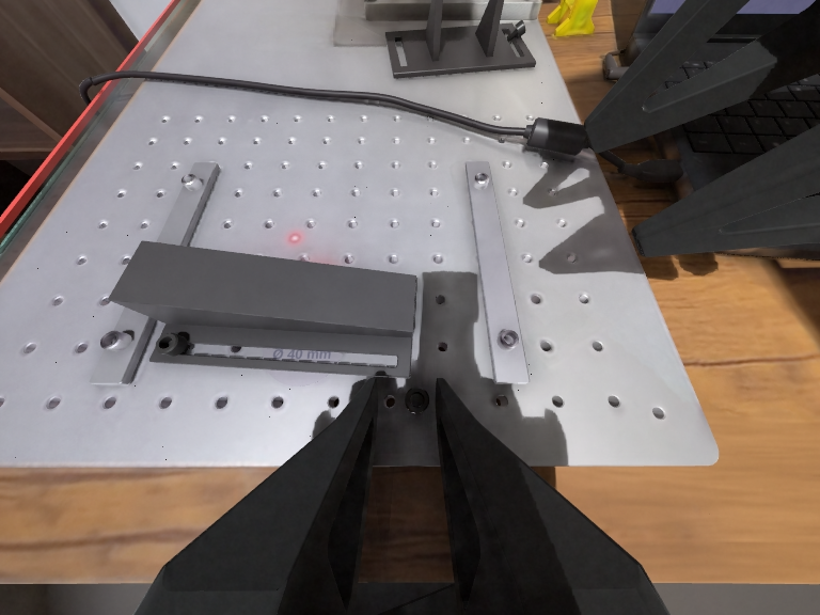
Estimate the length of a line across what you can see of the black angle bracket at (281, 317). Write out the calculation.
Actual size ≈ 12.4 cm
Endpoints: (109, 296), (413, 334)
Size in the image = √((413 - 109)² + (334 - 296)²) = 306 px
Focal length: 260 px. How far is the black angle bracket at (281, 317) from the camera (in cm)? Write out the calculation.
Distance = focal length · actual size / size in the image = 260 · 12.4 / 306 = 10.5 cm
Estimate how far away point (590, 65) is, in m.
0.251
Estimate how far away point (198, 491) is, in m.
0.117
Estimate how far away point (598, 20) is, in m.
0.285
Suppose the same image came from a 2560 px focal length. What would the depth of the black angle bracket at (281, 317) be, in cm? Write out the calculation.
Distance = focal length · actual size / size in the image = 2560 · 12.4 / 306 = 103.7 cm
